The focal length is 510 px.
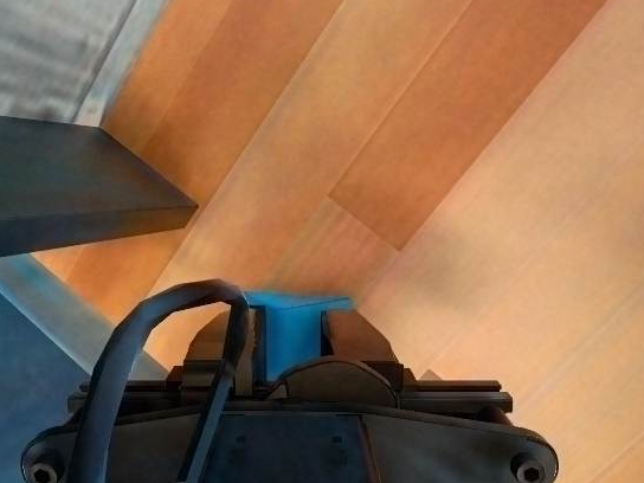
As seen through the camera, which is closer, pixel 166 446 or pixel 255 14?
pixel 166 446

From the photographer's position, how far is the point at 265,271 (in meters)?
0.172

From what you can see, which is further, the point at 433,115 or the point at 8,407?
the point at 8,407

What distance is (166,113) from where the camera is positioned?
0.170 metres

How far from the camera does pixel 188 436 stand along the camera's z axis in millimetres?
94

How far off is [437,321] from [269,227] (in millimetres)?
62

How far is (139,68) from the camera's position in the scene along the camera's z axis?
17.0 centimetres

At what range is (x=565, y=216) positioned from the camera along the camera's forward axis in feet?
0.496

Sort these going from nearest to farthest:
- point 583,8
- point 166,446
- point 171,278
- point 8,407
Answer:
point 166,446, point 583,8, point 171,278, point 8,407

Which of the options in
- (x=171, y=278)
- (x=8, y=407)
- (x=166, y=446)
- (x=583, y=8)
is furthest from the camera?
(x=8, y=407)

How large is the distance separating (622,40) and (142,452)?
155mm

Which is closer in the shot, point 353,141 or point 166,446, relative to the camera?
point 166,446

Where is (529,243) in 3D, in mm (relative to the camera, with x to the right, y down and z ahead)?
(61, 1, 154)

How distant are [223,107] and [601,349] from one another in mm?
138

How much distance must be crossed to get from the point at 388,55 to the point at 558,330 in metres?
0.096

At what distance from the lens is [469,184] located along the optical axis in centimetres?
15.5

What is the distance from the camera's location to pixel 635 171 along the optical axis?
0.480 ft

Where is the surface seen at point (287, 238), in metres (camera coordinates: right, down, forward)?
(-0.012, -0.001, 0.169)

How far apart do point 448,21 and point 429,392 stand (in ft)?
0.338

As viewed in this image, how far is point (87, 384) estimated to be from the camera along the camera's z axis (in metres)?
0.118

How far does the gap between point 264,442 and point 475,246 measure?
0.097m

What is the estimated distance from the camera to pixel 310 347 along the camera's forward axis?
0.519 ft

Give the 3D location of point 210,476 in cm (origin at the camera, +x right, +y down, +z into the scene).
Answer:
(-1.7, 3.5, 7.5)
